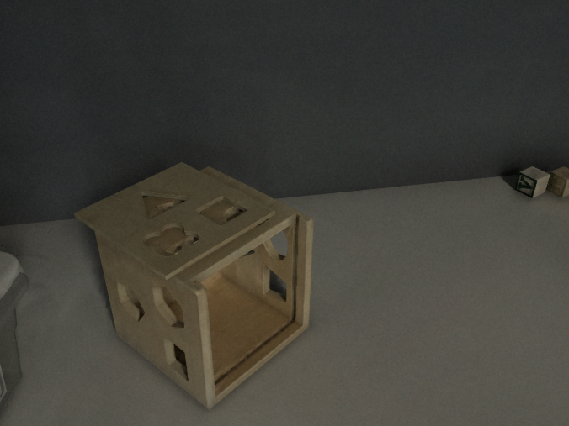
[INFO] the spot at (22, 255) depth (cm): 71
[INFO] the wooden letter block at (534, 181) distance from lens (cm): 80
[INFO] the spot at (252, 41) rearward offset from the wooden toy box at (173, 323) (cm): 18
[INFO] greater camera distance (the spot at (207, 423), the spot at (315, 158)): spot at (315, 158)
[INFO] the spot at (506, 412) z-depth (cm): 52
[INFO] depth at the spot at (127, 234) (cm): 50
